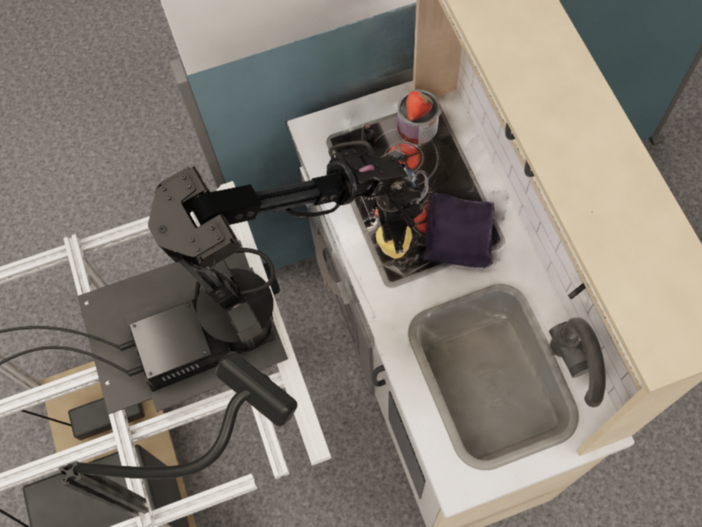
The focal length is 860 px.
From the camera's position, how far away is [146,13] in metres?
2.26

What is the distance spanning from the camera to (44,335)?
191.9 cm

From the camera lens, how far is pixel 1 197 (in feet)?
6.76

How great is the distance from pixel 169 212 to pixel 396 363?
0.45 meters

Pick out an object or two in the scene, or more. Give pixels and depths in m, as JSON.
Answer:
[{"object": "purple cloth", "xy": [467, 228], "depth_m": 1.272}]

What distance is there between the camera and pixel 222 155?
1.46m

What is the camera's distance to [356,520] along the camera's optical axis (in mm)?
1738

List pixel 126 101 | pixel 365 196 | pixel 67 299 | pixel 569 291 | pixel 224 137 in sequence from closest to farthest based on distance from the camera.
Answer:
pixel 365 196 < pixel 569 291 < pixel 224 137 < pixel 67 299 < pixel 126 101

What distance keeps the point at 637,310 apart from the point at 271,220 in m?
1.05

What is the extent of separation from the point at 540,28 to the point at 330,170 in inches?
11.19

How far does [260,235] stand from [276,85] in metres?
0.49

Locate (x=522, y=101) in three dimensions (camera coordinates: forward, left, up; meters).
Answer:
(0.874, -0.174, 0.164)

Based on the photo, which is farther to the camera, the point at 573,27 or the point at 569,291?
the point at 569,291

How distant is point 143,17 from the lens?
2.25 metres

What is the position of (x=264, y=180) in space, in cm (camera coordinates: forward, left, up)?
(158.7, 15.9, 15.2)

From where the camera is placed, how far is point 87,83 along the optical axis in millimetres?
2179

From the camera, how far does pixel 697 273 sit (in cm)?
79.4

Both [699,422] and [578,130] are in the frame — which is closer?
[578,130]
